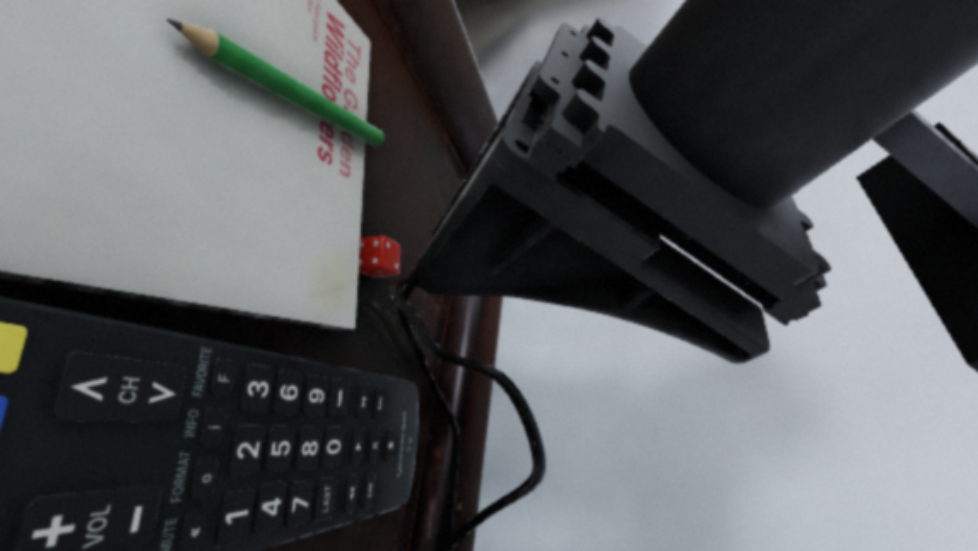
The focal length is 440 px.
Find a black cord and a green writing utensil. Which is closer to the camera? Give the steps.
Black cord: at (522, 490), depth ≈ 16.9 cm
Green writing utensil: at (233, 62), depth ≈ 11.8 cm
Comparison: 11.8 < 16.9
Closer: green writing utensil
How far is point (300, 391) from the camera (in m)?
0.121
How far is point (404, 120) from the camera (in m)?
0.230
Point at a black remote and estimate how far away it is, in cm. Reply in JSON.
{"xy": [4, 416], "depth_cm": 6.6}
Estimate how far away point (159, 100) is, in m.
0.105
